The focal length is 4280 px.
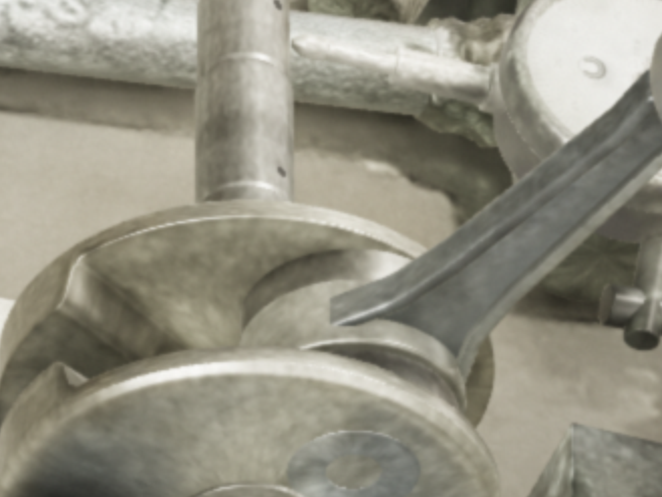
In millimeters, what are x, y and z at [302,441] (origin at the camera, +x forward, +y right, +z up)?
(779, -5, -35)

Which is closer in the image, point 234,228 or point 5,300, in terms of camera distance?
point 234,228

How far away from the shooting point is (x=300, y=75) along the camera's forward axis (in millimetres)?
1117

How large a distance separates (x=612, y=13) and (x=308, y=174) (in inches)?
9.66

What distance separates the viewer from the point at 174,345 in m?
0.812

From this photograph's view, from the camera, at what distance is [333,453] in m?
0.781

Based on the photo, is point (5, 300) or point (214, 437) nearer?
point (214, 437)

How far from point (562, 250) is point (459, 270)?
19mm

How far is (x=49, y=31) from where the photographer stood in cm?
109.8

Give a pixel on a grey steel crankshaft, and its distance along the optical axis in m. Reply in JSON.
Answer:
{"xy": [260, 451], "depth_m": 0.781}

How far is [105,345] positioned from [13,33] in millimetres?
308

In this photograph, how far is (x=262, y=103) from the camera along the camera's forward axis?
0.856 m

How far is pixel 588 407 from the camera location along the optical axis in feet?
3.646

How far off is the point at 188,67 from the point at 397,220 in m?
0.071

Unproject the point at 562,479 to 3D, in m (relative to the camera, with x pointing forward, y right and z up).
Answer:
(1.026, 0.055, -0.056)

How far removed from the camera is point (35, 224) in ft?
3.580

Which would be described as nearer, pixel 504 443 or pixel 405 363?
pixel 405 363

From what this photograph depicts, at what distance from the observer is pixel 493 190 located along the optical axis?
3.774ft
